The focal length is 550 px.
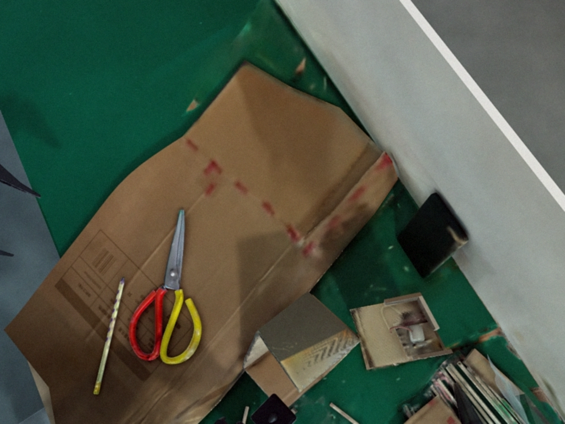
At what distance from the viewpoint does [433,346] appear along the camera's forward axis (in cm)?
62.8

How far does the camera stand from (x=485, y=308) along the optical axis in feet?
2.693

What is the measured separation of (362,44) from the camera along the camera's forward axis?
69.3 centimetres

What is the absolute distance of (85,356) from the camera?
0.874 metres

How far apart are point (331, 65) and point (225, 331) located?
46.6cm

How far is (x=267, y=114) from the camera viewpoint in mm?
938

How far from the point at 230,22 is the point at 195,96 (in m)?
0.162

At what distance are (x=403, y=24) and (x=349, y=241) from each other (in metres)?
0.395

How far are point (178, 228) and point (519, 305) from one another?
50.8 centimetres

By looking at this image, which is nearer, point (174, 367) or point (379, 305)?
point (379, 305)

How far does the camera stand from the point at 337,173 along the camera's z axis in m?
0.884

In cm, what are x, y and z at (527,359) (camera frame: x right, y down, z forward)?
(34.0, 20.4, 76.2)

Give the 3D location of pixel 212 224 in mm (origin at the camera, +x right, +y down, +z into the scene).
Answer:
(-112, 20, 879)

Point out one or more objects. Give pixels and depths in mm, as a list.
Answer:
- black rectangular slab (424,234): 794 mm
- thin spotted stick (105,351): 859 mm
- open brown cardboard box (312,352): 633 mm
- scissors (174,263): 867 mm

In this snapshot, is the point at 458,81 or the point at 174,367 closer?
the point at 458,81

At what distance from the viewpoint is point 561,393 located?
702 millimetres

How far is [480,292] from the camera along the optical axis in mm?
809

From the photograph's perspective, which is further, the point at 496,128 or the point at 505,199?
the point at 505,199
